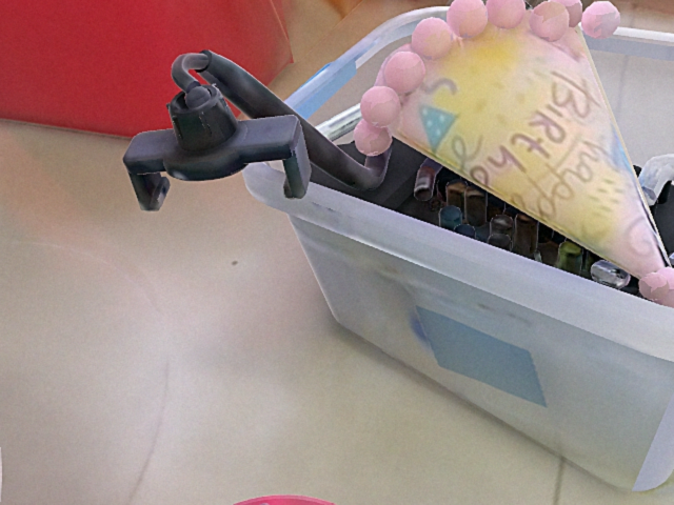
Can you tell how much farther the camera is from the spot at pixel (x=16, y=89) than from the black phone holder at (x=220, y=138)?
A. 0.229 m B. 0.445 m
B
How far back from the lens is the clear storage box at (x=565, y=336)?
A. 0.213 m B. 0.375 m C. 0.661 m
B
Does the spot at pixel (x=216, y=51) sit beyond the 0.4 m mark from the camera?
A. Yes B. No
A
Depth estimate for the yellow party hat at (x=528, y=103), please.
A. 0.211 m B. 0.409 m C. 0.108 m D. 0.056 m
B
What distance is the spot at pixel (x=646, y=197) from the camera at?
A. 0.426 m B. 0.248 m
A
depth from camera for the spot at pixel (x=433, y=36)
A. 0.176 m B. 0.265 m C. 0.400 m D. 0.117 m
C
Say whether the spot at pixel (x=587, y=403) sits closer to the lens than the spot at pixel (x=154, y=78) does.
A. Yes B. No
A
